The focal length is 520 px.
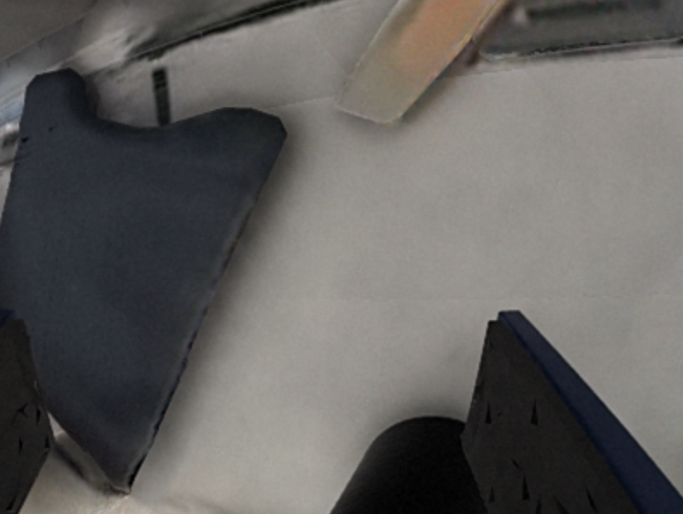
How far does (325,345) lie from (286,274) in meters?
0.028

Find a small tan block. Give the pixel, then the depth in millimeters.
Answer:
[427,2], 134 millimeters

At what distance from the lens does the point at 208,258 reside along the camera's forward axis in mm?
171

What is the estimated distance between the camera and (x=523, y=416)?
0.064 m

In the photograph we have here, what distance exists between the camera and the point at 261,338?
0.607ft

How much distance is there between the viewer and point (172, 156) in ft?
0.549

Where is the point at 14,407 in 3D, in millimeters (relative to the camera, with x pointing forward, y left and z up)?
(65, 48, -23)

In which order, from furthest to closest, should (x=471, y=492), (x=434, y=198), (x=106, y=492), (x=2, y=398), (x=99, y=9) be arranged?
1. (x=106, y=492)
2. (x=99, y=9)
3. (x=434, y=198)
4. (x=471, y=492)
5. (x=2, y=398)

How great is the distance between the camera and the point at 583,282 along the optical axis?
140 mm

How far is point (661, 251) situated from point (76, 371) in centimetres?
22.8

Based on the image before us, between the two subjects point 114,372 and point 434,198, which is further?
point 114,372

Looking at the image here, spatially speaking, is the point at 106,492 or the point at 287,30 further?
the point at 106,492

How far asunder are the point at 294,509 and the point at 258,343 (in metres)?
0.072

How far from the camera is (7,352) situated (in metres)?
0.063

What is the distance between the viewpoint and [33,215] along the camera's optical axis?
20.1 cm

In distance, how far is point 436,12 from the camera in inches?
5.26

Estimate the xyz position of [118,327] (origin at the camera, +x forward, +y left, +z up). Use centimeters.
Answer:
(19.3, 8.8, -2.8)

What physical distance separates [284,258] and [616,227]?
0.106 meters
